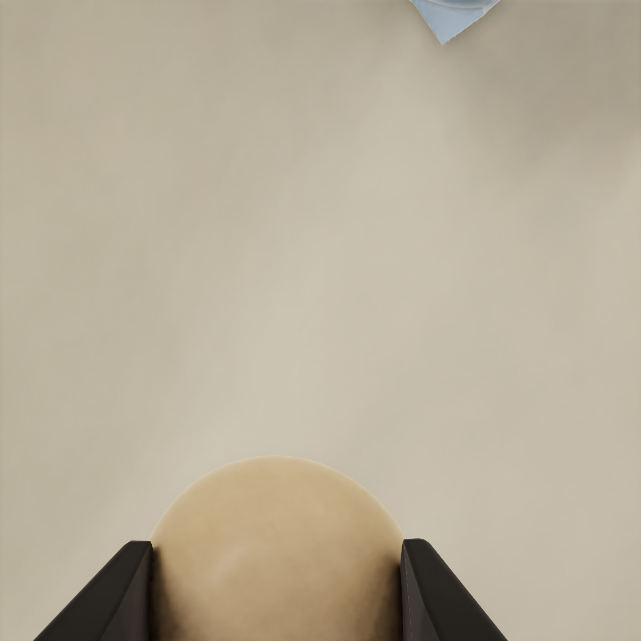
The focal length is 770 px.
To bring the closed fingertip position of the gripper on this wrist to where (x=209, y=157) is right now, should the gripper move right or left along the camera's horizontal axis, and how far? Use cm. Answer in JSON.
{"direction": "left", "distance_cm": 2.5}

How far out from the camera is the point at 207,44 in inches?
8.04

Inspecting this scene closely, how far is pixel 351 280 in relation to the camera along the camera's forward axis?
214 millimetres

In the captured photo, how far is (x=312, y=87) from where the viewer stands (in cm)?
20.7

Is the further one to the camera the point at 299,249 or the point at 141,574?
the point at 299,249

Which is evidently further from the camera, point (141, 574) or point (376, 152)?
point (376, 152)

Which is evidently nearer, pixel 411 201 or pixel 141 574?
pixel 141 574

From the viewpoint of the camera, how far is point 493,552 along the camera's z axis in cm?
22.5

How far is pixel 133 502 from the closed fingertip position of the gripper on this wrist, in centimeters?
12.7

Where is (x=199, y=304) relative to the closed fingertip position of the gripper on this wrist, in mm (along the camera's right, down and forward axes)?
(-28, -38, 111)

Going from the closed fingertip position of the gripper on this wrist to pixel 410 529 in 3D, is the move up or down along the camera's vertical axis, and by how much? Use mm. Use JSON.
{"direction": "down", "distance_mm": 27}

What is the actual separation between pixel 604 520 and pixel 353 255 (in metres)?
0.11

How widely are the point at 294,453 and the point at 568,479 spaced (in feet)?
0.26

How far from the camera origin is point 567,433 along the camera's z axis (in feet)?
0.73

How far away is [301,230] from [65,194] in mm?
64

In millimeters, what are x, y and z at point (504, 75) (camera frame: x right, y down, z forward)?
(50, -67, 209)

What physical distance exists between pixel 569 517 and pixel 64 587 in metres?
0.15

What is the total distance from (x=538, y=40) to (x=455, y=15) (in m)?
0.04

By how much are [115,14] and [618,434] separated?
0.18m

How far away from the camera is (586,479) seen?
22.4cm

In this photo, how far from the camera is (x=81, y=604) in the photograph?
0.264 feet

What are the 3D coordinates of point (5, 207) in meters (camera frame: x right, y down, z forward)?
(-0.085, -0.030, 0.207)

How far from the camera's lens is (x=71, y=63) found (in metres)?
0.20

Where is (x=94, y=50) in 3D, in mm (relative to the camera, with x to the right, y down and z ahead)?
(-60, -71, 203)

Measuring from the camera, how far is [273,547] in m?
0.09
